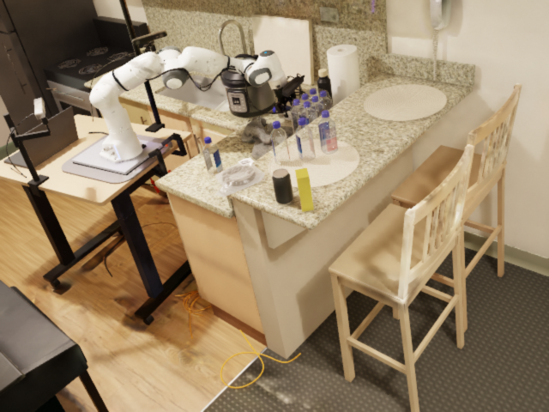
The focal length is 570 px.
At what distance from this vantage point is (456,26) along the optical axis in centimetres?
252.1

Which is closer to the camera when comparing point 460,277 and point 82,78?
point 460,277

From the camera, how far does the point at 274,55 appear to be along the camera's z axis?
8.637ft

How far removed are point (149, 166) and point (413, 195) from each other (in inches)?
49.01

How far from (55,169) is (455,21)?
2043mm

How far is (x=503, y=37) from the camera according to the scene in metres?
2.407

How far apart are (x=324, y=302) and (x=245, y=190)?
3.003 ft

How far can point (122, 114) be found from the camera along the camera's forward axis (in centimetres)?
263.3

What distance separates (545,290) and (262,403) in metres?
1.506

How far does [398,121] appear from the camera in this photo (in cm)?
245.1

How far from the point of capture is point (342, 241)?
2.791 metres

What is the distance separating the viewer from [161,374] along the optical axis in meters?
2.764

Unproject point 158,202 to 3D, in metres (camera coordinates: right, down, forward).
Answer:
(-0.832, -0.021, 4.046)

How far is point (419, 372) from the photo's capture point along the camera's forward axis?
254.4cm

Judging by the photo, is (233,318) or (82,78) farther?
(82,78)

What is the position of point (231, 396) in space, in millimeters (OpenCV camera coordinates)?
(-199, 875, 2594)

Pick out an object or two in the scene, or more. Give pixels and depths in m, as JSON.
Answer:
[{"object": "bar stool", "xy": [392, 269], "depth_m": 2.128}, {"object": "empty round woven placemat", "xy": [410, 99], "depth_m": 2.596}, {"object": "black can", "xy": [283, 190], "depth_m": 2.031}]

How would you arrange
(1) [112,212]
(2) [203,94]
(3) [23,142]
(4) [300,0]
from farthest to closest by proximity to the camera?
(1) [112,212] > (2) [203,94] > (4) [300,0] > (3) [23,142]
